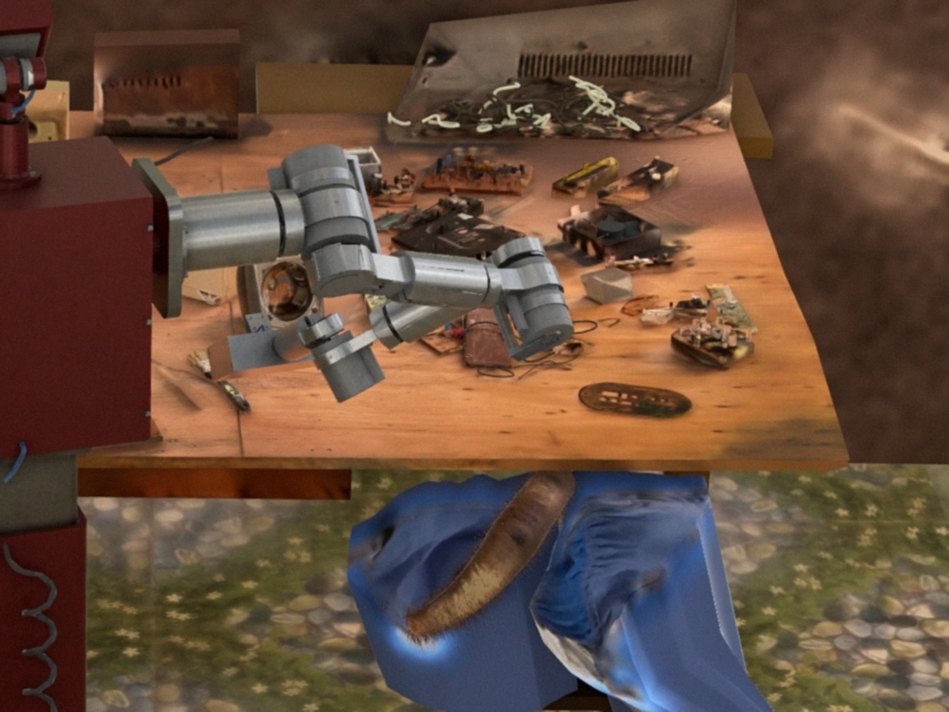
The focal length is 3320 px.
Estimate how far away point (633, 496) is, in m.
4.176
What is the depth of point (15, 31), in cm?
345.0
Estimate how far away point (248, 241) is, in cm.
360.0
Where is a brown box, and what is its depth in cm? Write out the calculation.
Pixel: (145, 83)
Edges: (94, 82), (238, 84)
Apparent size = √((238 − 94)² + (84 − 82)²) = 144 px
Physical size ≈ 21.6 cm
Depth = focal length × physical size ÷ apparent size = 3320 × 21.6 ÷ 144 = 498.0 cm
